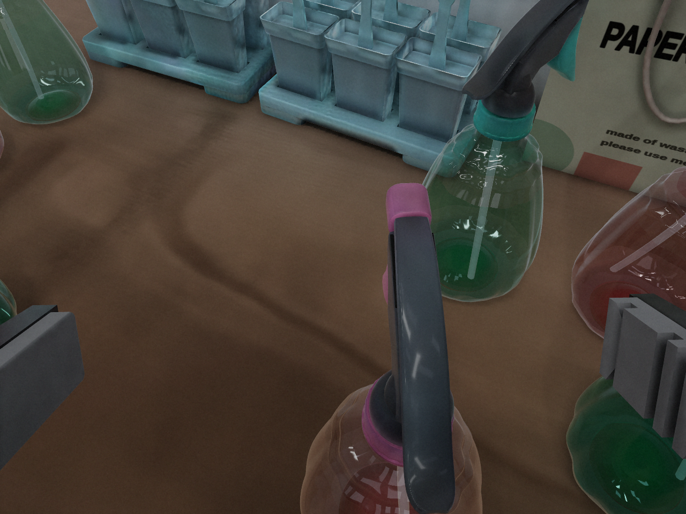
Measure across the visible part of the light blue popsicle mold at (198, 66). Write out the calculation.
Physical size ≈ 20.3 cm
Endpoints: (90, 58), (274, 73)
Size in pixels = √((274 − 90)² + (73 − 58)²) = 185 px
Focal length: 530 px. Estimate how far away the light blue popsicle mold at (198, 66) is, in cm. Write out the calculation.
Depth = focal length × physical size ÷ size in pixels = 530 × 20.3 ÷ 185 = 58.2 cm
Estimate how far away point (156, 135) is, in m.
0.491
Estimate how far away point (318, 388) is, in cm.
33.4
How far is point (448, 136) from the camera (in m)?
0.440
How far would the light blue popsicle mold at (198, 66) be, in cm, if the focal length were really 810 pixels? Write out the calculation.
Depth = focal length × physical size ÷ size in pixels = 810 × 20.3 ÷ 185 = 88.9 cm
